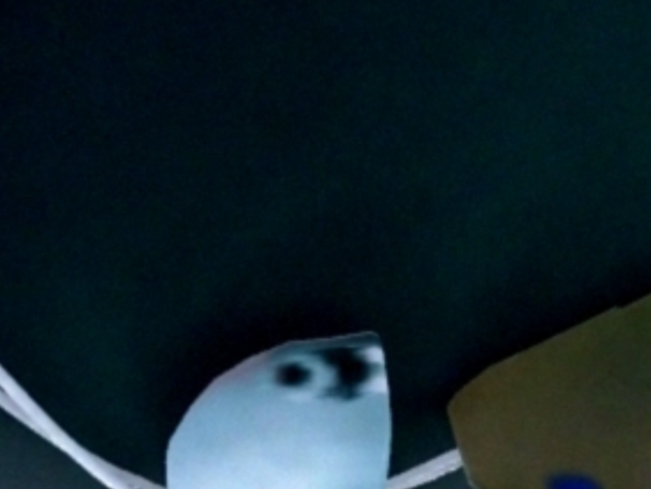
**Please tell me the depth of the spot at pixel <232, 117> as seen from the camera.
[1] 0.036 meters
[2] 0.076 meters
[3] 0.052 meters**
[2]

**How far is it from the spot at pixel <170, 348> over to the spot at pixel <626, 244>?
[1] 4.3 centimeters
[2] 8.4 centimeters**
[2]

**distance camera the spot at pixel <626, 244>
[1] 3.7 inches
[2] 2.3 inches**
[1]

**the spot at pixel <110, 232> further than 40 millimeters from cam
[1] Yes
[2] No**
[1]

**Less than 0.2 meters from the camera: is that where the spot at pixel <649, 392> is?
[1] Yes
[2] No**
[1]

